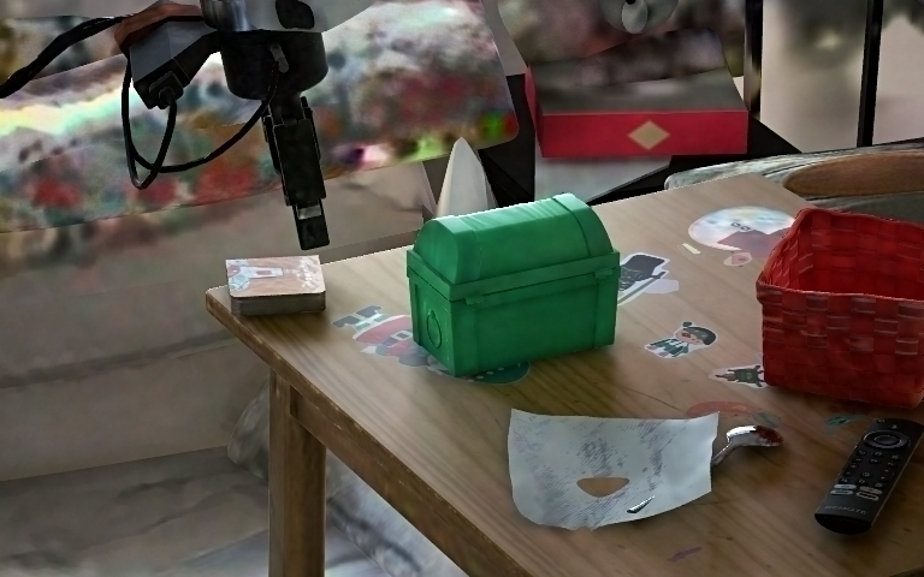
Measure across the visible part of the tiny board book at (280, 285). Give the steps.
Actual size ≈ 7.2 cm
Opposite edges: (227, 288), (323, 283)
Size in pixels = √((323 - 227)² + (288 - 283)²) = 96 px
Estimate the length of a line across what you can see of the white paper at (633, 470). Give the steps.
Actual size ≈ 13.5 cm
Opposite edges: (509, 469), (709, 471)
Size in pixels = √((709 - 509)² + (471 - 469)²) = 200 px
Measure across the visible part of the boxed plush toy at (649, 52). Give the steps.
Actual size ≈ 5.9 cm
Opposite edges: (648, 33), (651, 80)
Size in pixels = √((651 - 648)² + (80 - 33)²) = 47 px
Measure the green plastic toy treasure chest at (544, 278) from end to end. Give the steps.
Actual size ≈ 15.4 cm
Opposite edges: (410, 305), (619, 264)
Size in pixels = √((619 - 410)² + (305 - 264)²) = 213 px
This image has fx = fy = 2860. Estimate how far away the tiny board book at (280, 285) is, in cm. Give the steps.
Distance = focal length × actual size / size in pixels = 2860 × 7.2 / 96 = 214.5 cm
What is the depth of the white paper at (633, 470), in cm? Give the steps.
Distance = focal length × actual size / size in pixels = 2860 × 13.5 / 200 = 193.1 cm
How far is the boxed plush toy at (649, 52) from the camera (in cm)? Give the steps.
Distance = focal length × actual size / size in pixels = 2860 × 5.9 / 47 = 359.0 cm
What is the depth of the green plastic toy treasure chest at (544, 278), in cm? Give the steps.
Distance = focal length × actual size / size in pixels = 2860 × 15.4 / 213 = 206.8 cm
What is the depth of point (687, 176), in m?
3.265
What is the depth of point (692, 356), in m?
2.064
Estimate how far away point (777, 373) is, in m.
2.009
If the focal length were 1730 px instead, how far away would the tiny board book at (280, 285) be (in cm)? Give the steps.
Distance = focal length × actual size / size in pixels = 1730 × 7.2 / 96 = 129.8 cm
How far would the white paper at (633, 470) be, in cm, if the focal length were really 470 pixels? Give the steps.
Distance = focal length × actual size / size in pixels = 470 × 13.5 / 200 = 31.7 cm
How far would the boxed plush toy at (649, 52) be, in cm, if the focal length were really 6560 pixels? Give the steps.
Distance = focal length × actual size / size in pixels = 6560 × 5.9 / 47 = 823.5 cm
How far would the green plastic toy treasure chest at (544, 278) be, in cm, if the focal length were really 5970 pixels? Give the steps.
Distance = focal length × actual size / size in pixels = 5970 × 15.4 / 213 = 431.6 cm
